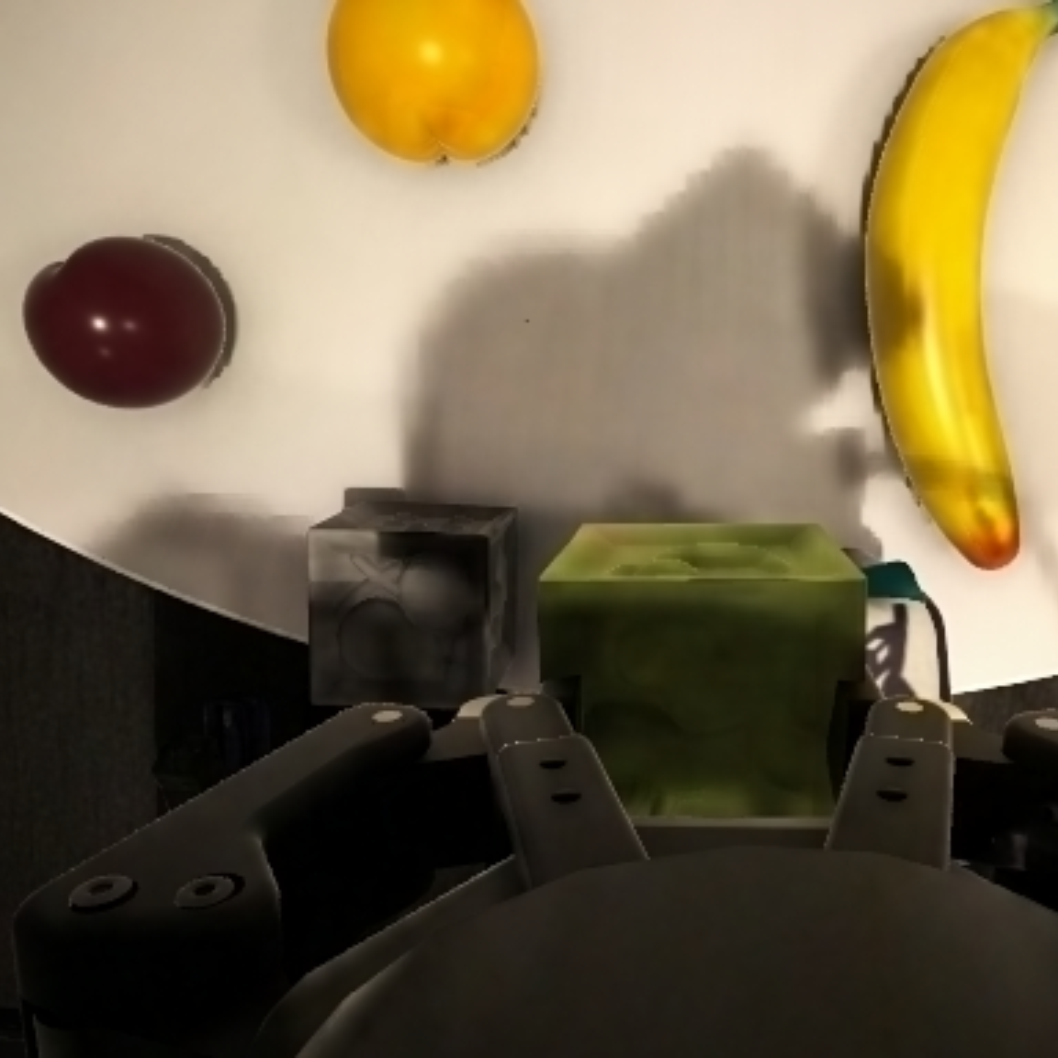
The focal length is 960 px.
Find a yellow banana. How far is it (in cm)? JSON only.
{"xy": [940, 395], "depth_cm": 29.4}
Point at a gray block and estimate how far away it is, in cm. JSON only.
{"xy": [450, 585], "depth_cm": 28.4}
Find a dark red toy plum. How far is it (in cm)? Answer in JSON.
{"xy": [89, 329], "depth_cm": 27.4}
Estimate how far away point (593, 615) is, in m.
0.160
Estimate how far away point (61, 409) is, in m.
0.328
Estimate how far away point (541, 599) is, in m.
0.156
